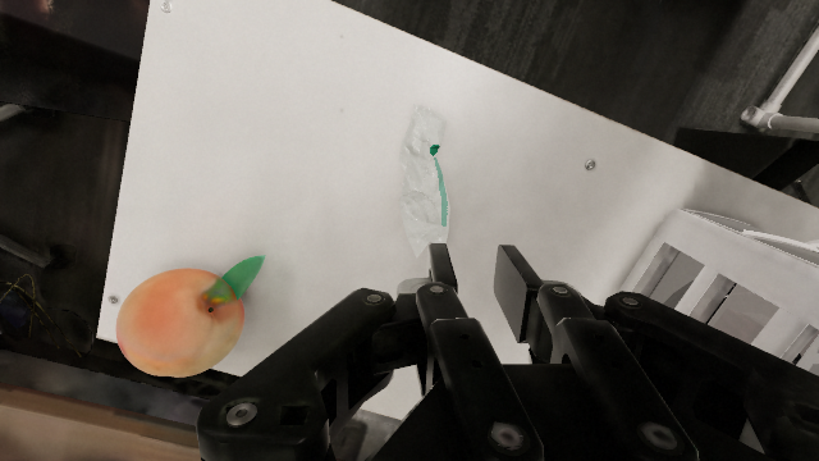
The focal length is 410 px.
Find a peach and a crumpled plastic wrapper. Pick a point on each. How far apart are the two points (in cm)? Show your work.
Peach: at (165, 333), depth: about 25.0 cm
Crumpled plastic wrapper: at (431, 226), depth: about 29.6 cm
Difference in the image plane: about 17.7 cm
Depth difference = 29.6 - 25.0 = 4.6 cm
Total distance = sqrt(difference in the image plane^2 + depth difference^2) = sqrt(17.7^2 + 4.6^2) = 18.3 cm
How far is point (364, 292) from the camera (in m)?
0.117
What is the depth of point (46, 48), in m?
0.570
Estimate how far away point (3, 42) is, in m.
0.566
